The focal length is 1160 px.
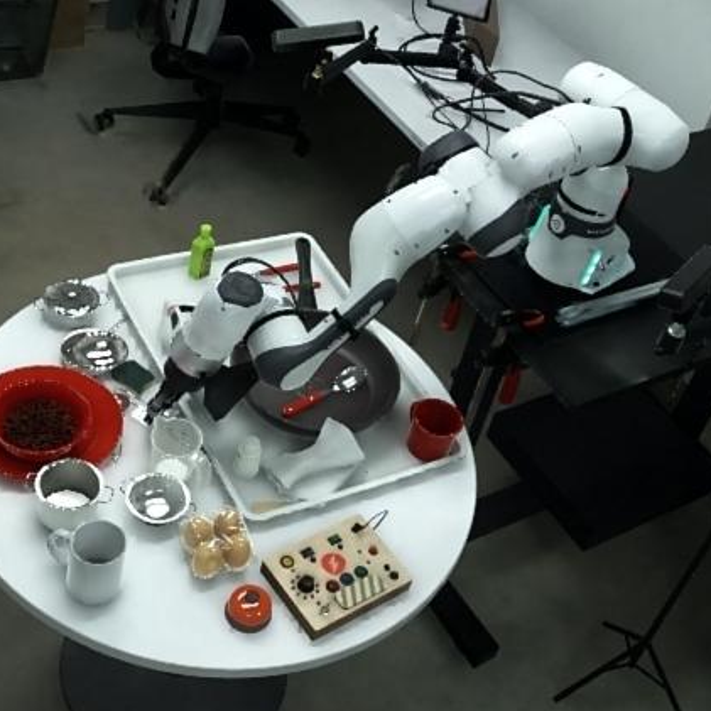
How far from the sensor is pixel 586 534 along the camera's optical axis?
2.769 m

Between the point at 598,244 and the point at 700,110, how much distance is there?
1157mm

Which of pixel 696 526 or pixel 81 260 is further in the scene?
pixel 81 260

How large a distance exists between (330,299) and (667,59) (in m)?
1.382

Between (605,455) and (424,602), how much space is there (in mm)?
1191

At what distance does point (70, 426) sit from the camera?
1.919m

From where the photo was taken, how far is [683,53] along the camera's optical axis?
307.4 centimetres

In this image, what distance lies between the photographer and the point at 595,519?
276.4 centimetres

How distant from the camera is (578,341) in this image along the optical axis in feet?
6.968

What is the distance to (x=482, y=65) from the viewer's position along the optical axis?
3213 millimetres

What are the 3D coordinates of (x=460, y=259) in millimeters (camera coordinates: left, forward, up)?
(-201, 2225, 185)

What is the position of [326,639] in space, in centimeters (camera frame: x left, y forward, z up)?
(4.3, 177.4, -42.6)

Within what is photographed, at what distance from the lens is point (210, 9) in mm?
3322

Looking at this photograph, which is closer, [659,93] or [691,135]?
[691,135]

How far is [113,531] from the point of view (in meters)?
1.732

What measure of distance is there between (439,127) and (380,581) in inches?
56.61

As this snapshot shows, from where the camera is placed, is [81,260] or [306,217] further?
[306,217]
